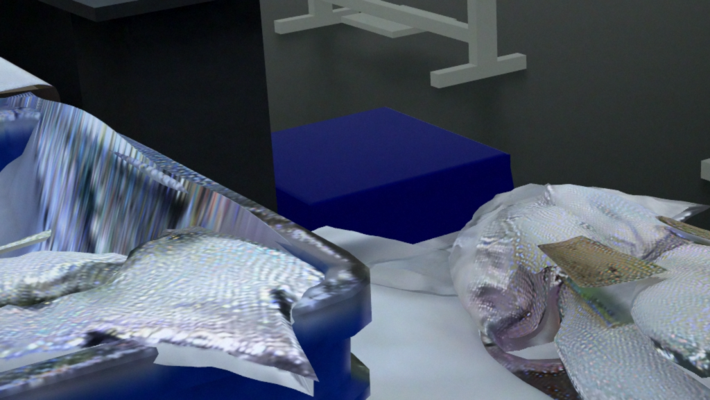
[request] please estimate depth for the spot at <31, 179>
a) 884 mm b) 1272 mm c) 1829 mm
[reply] a) 884 mm
[request] Compute the depth of the spot at <456, 236> in camera coordinates.
a) 1258 mm b) 2556 mm c) 305 mm d) 619 mm
[reply] a) 1258 mm
[request] The spot at <28, 59> nearer to the lens than the spot at <328, 398>?
a) Yes b) No
[reply] b) No
[request] Estimate the distance between the camera and the spot at <159, 242>.
a) 662 mm b) 387 mm
[reply] a) 662 mm
[request] How far away does the spot at <64, 343> sit from the point where this was shot?
a) 344 mm b) 218 mm c) 541 mm d) 852 mm
[reply] c) 541 mm
[request] how far apart the spot at <456, 236> and the spot at <33, 275>
a) 1321 mm b) 663 mm
[reply] b) 663 mm
[request] Find the distance between the spot at <328, 398> and the spot at <28, 59>.
a) 1174 mm b) 1946 mm c) 3226 mm
[reply] a) 1174 mm
[request] Give me the depth of the spot at <33, 275>.
a) 403 mm b) 1621 mm c) 1019 mm d) 641 mm
[reply] d) 641 mm
